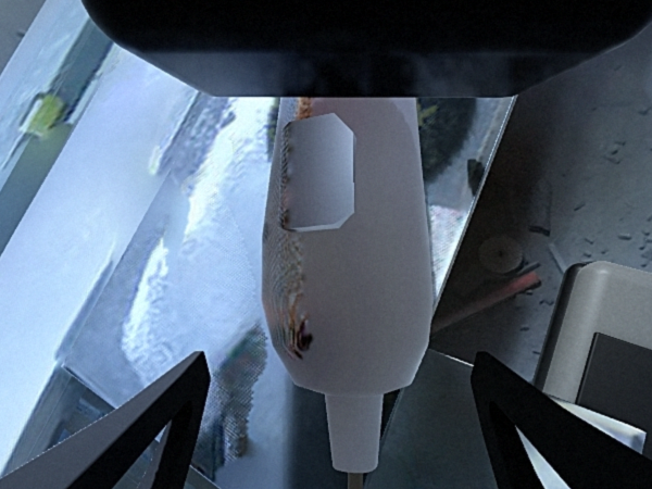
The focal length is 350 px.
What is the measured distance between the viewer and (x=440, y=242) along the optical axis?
0.170m

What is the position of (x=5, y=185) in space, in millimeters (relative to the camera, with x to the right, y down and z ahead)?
(-237, -43, 274)

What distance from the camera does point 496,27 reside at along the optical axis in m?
0.024

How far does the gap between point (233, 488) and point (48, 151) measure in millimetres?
284

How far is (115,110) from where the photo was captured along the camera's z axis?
0.938 ft

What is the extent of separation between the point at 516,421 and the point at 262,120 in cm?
20.8

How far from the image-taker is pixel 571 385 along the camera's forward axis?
0.588 meters

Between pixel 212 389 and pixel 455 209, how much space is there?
0.157 metres

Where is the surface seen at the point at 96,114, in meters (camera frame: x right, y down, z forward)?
(-0.183, -0.103, 0.293)

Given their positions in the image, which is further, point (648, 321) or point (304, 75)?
point (648, 321)

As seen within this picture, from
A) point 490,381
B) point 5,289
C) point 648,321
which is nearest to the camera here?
point 490,381

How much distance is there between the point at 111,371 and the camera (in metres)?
0.217

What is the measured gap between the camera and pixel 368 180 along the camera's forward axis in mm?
115

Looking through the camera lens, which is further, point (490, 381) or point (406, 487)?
point (406, 487)

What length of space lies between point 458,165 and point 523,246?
0.781 metres

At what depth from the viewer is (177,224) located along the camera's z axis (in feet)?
0.757

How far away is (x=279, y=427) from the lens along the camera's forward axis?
0.566 ft

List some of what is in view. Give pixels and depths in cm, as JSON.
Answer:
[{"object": "dark grey disc", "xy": [491, 248], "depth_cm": 86.2}, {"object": "red bar", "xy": [501, 296], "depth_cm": 81.9}]
